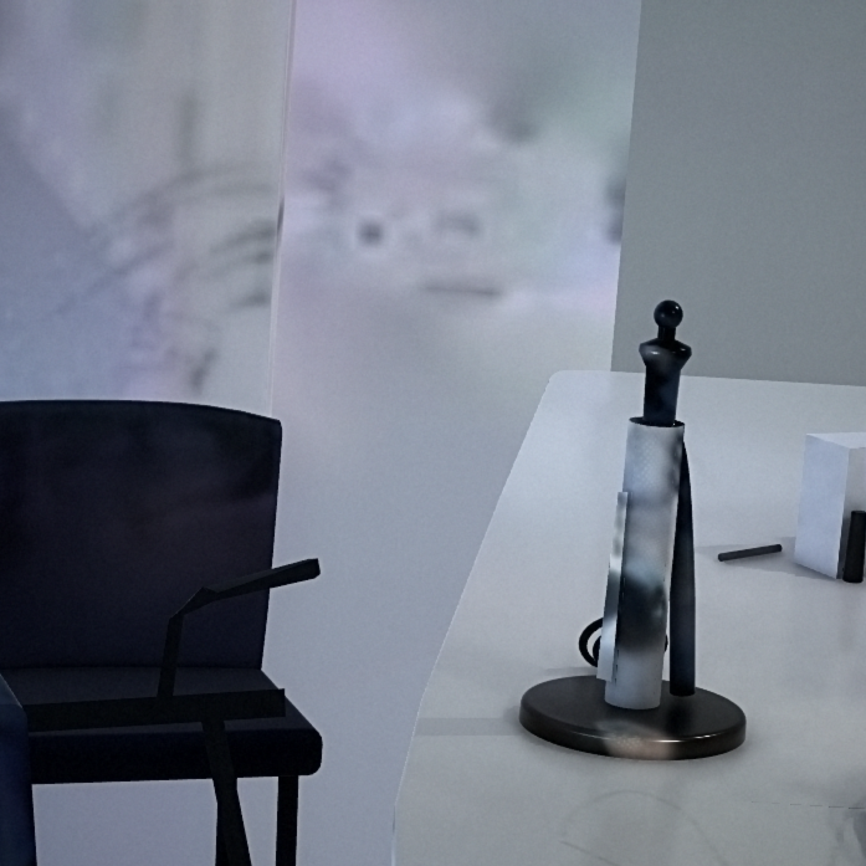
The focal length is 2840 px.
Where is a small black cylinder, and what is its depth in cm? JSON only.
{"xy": [855, 528], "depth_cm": 267.2}
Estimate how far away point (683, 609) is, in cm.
213.9
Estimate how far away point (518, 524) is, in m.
2.82
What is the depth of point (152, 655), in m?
3.12
